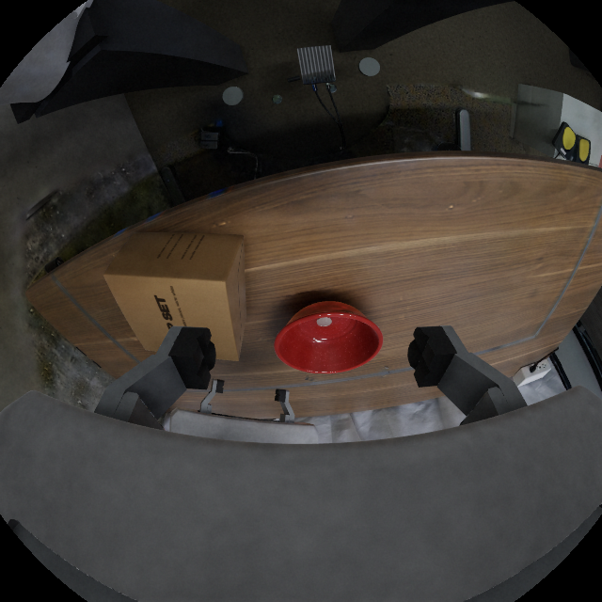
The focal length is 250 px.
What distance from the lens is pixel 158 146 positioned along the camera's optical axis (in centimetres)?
89.0

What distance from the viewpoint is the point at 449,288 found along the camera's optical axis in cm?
35.4

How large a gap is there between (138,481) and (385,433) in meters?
0.812

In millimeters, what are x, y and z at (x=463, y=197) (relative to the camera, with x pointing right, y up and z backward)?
(194, 124, -244)

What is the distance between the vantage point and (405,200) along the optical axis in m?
0.256

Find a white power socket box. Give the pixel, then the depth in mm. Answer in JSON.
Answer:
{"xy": [522, 376], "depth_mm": 590}

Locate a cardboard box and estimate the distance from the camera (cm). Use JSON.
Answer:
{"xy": [202, 262], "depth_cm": 24.8}

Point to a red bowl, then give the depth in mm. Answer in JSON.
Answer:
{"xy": [344, 332], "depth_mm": 429}

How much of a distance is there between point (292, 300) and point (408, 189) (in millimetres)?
223

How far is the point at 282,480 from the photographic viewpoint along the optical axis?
0.121 ft

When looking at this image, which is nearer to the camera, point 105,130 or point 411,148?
point 105,130

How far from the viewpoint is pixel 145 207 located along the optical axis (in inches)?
35.58

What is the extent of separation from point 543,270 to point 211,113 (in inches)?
47.37

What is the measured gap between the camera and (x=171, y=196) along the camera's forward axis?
1.061m

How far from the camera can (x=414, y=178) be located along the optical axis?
0.235 metres

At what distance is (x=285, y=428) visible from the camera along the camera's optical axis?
1.008 feet

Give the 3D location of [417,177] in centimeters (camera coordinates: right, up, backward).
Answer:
(12.6, 13.4, -23.4)

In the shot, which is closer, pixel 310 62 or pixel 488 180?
pixel 488 180

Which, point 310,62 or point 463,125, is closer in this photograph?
point 310,62

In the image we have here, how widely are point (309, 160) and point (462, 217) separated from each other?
0.901m
